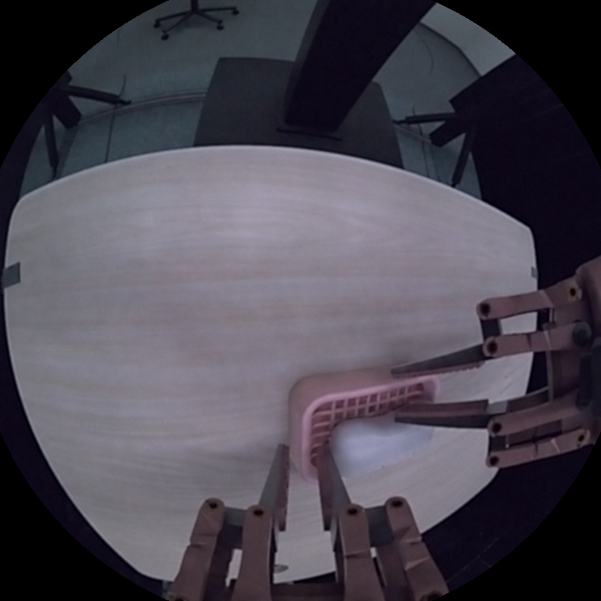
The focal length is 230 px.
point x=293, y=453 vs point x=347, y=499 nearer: Point x=347, y=499
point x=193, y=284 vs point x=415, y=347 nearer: Point x=193, y=284
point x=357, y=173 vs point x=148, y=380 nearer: Point x=148, y=380
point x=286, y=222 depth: 15.1 cm
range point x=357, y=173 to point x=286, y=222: 7.8 cm
